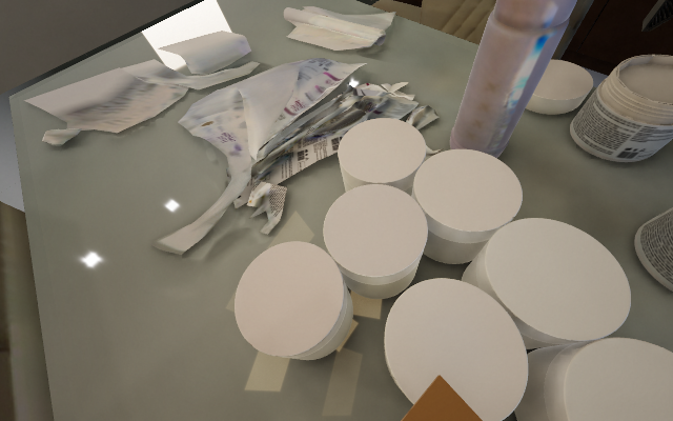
- distance from camera to the label near (157, 73): 65cm.
- the blank white jar near (394, 287) z-depth: 28cm.
- the point at (400, 323) depth value: 21cm.
- the point at (1, 322) z distance from camera: 39cm.
